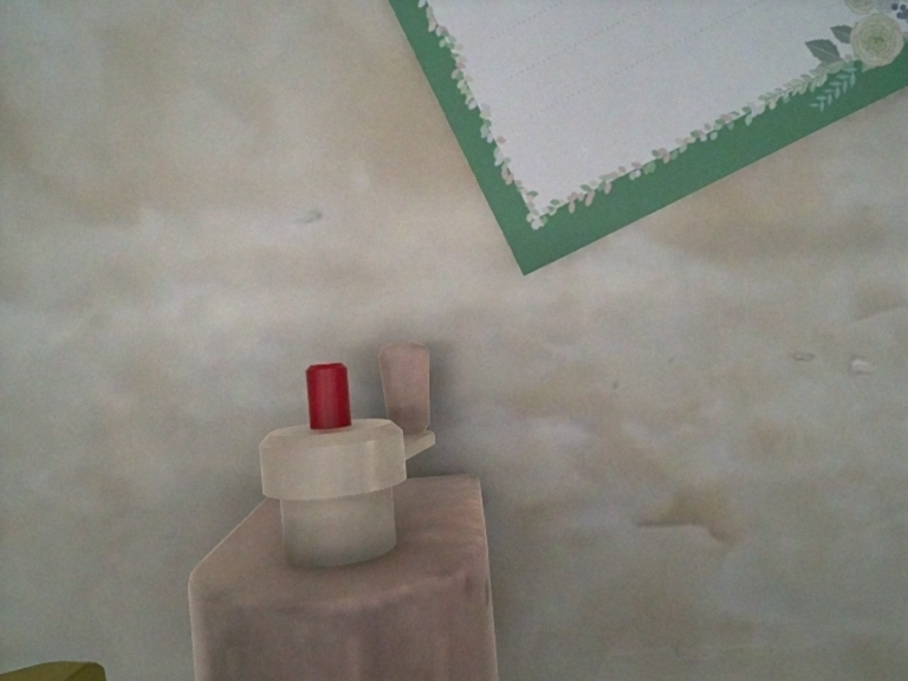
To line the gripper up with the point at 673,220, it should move 0.05 m right and 0.03 m up.
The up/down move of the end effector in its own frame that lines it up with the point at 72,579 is 0.06 m down.
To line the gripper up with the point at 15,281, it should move 0.12 m left and 0.02 m up.
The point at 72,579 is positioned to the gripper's left.
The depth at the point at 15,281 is 0.21 m.
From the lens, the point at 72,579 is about 0.21 m away.
